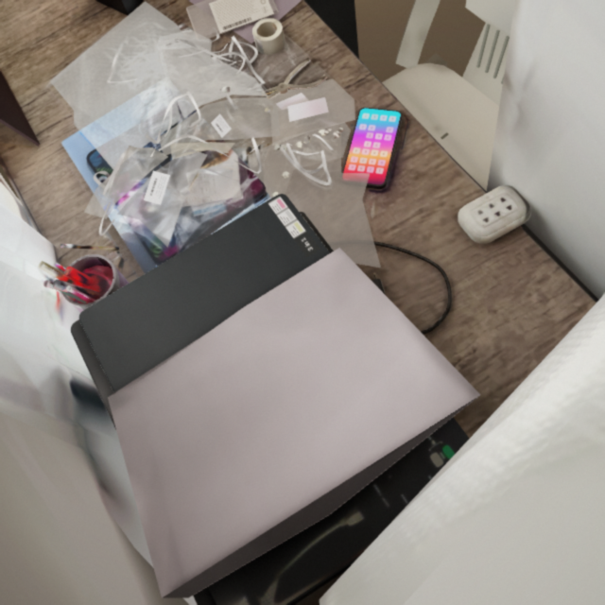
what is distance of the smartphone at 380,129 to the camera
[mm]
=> That's 1135 millimeters.
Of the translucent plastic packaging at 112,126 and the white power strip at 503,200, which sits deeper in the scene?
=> It's the translucent plastic packaging.
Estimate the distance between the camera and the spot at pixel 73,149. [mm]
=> Around 1195 millimeters.
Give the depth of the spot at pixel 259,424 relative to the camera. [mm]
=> Roughly 778 millimeters from the viewpoint.
